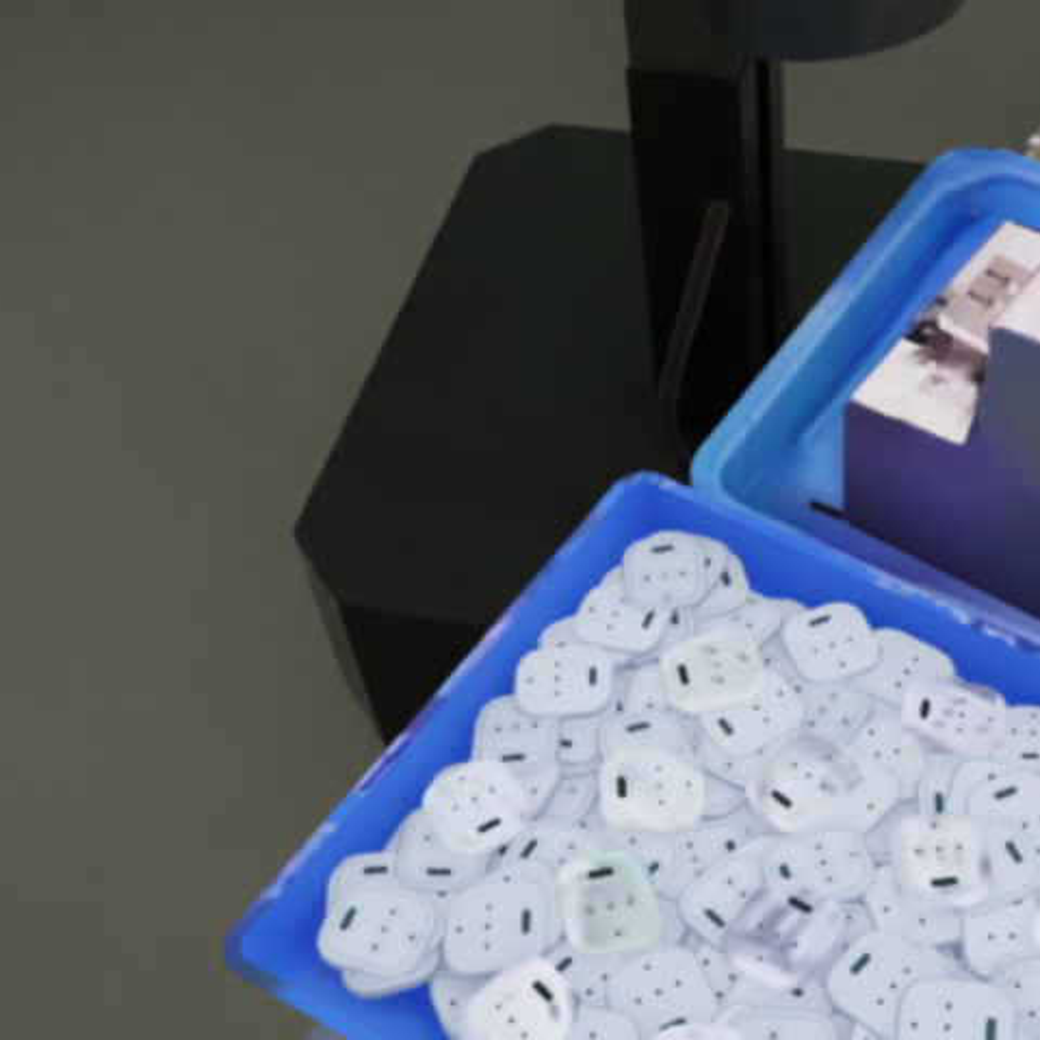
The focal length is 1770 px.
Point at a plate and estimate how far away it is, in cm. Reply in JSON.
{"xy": [393, 917], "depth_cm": 58.7}
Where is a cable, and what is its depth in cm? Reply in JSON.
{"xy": [670, 436], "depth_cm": 75.3}
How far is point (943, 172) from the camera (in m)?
0.823
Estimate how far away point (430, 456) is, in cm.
146.6
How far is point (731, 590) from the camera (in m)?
0.673
